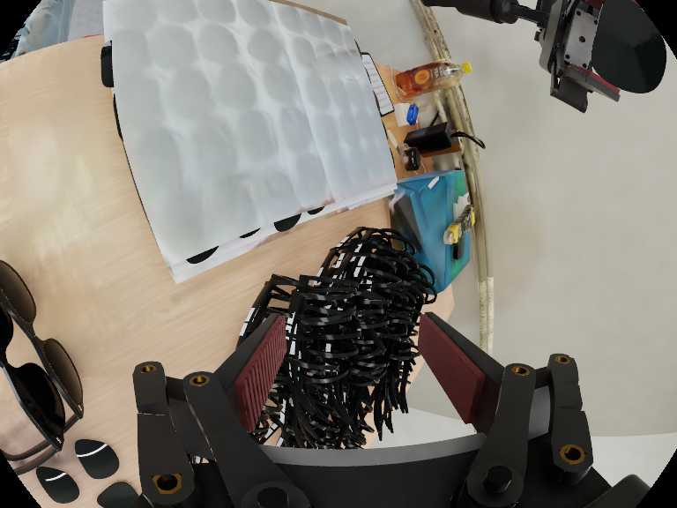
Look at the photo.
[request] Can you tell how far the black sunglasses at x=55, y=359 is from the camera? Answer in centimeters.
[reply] 11.3 centimeters
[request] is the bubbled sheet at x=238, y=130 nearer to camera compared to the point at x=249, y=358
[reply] nope
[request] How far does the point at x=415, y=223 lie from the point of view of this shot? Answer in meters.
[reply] 0.502 meters
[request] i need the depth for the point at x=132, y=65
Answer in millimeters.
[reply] 138 millimeters
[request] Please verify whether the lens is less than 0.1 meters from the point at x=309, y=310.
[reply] nope
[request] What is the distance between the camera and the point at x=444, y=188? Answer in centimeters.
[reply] 47.8 centimeters
